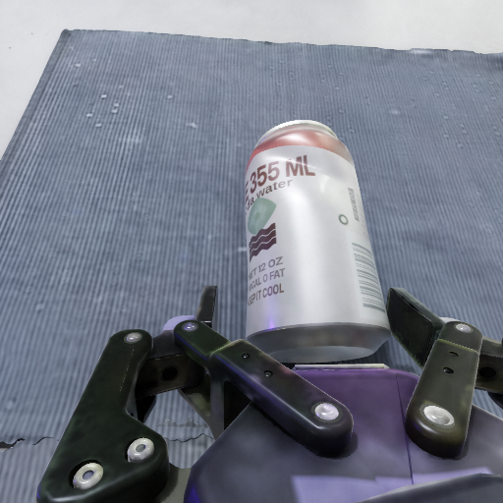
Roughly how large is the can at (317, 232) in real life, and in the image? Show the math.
True size ≈ 12.7 cm
Edges: (317, 121), (319, 362)
Apparent size = sqrt((319 - 317)^2 + (362 - 121)^2) = 241 px
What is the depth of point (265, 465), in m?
0.066
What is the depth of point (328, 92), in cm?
27.7
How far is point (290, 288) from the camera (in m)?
0.127
